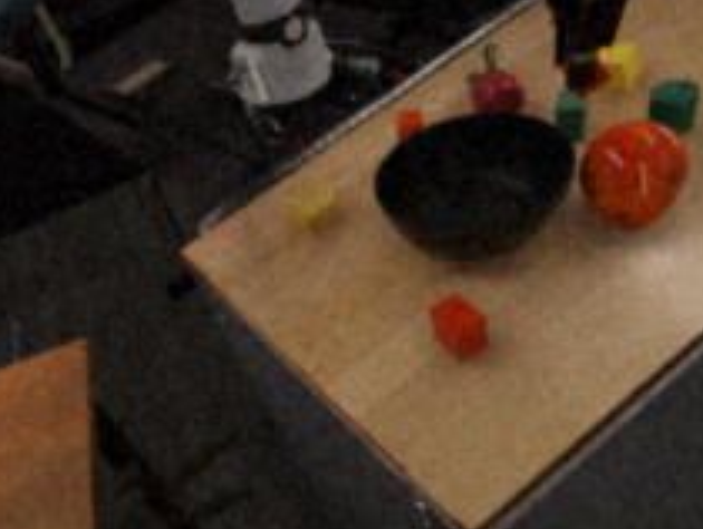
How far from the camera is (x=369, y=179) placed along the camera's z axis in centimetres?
71.7

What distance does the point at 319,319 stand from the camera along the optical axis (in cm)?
57.8

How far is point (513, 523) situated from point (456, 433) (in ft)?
0.233

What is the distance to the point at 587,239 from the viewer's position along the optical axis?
582 mm

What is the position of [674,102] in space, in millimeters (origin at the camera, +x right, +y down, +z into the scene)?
(285, -144, 630)

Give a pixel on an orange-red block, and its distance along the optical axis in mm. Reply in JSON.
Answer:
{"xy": [470, 339], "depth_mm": 500}

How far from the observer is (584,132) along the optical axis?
2.193 feet

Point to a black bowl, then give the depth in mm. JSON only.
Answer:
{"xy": [483, 195], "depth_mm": 647}

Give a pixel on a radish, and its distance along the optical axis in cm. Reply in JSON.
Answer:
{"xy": [513, 95], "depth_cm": 70.3}

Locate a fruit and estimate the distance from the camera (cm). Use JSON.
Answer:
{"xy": [631, 169], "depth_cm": 54.1}

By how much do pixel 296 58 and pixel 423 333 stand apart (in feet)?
2.232

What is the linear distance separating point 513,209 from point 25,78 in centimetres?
55.8

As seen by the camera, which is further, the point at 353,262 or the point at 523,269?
the point at 353,262

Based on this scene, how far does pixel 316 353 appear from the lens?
21.65 inches

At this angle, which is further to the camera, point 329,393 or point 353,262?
point 353,262

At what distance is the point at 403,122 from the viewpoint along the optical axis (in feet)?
2.376

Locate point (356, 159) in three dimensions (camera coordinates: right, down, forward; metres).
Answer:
(0.000, -0.123, 0.752)

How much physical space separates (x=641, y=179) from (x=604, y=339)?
0.134 meters

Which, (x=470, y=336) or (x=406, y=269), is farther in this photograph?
(x=406, y=269)

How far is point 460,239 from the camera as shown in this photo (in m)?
0.533

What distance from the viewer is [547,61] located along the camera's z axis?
31.53 inches
